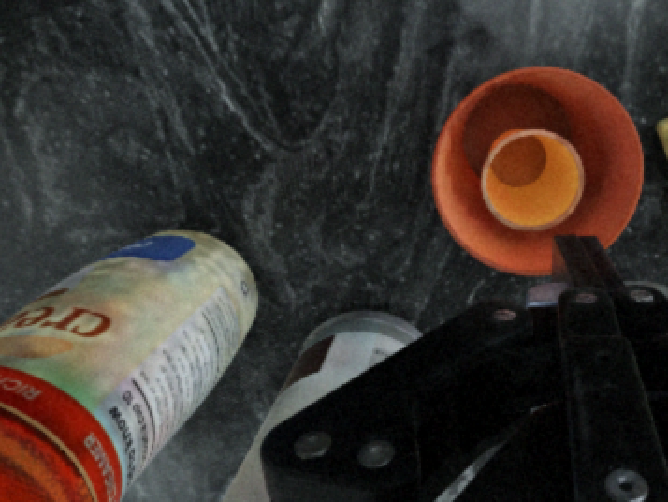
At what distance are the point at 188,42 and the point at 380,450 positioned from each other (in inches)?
9.64

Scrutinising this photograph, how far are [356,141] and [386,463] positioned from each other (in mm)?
217

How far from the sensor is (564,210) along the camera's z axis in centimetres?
21.9

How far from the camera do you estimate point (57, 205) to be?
1.076 feet

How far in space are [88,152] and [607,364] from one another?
0.927ft

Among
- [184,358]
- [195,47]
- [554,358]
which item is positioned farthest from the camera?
[195,47]

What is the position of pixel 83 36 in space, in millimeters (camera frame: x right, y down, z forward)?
(-105, -98, 295)

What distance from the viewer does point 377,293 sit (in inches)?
12.13

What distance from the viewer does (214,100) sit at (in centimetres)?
29.2

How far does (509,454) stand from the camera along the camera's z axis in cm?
8.3

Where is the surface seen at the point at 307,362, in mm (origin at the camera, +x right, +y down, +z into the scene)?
(-7, 51, 280)

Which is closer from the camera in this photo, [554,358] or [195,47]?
[554,358]

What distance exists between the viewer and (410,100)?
0.27 meters

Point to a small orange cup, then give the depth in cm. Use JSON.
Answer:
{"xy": [526, 197], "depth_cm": 25.3}

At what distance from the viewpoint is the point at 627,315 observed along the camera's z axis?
10.7 centimetres

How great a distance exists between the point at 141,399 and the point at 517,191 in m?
0.17

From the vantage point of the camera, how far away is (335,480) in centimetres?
8.2

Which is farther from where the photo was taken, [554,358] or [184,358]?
[184,358]
